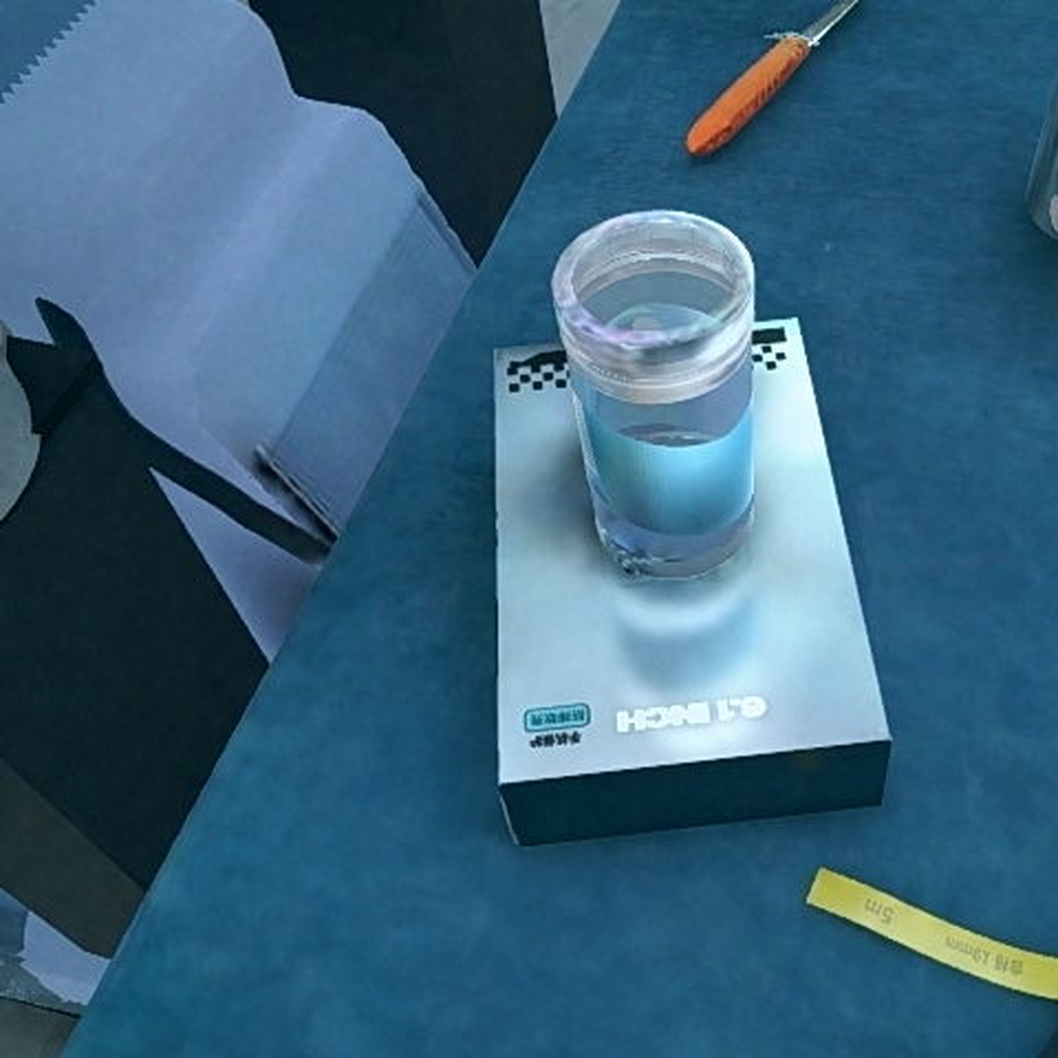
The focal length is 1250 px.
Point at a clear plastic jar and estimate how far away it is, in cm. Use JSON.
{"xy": [666, 455], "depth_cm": 36.0}
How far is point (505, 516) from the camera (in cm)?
43.3
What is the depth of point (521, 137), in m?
0.927
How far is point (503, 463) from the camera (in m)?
0.448
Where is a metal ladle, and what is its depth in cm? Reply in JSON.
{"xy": [730, 100], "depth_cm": 63.1}
